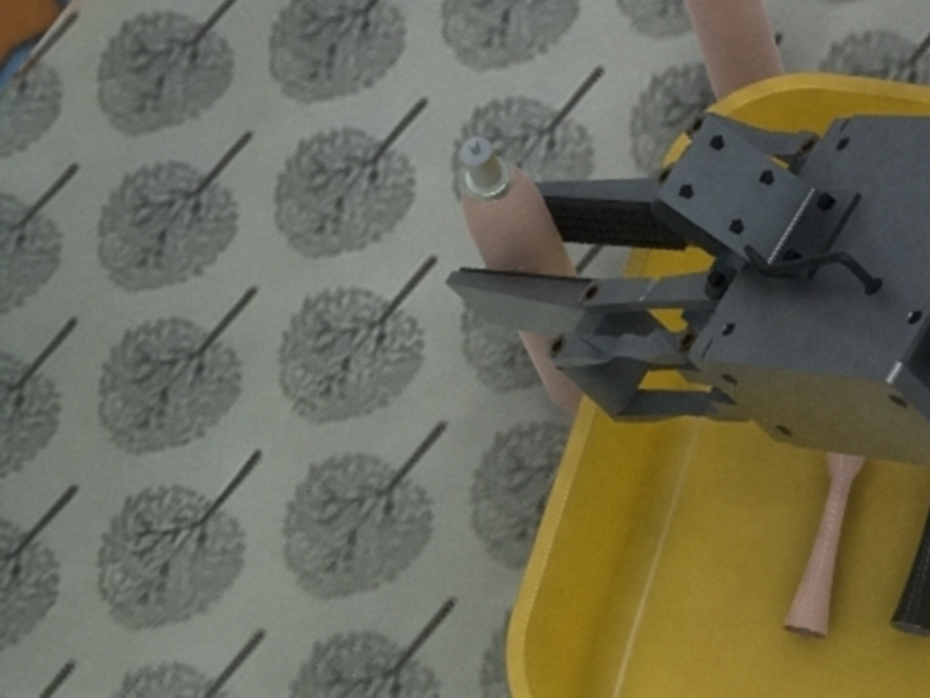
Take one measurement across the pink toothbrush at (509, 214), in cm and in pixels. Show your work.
Physical span ≈ 2.3 cm
Edge pixels: (470, 232), (543, 199)
Apparent span = √((543 - 470)² + (232 - 199)²) = 80 px
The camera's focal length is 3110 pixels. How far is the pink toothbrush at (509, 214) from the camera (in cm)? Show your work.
Depth = focal length × physical span / apparent span = 3110 × 2.3 / 80 = 89.4 cm
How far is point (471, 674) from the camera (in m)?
0.977
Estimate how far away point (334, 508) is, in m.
1.014
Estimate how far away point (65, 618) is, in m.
1.014
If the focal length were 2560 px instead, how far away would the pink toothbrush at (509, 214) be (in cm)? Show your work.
Depth = focal length × physical span / apparent span = 2560 × 2.3 / 80 = 73.6 cm
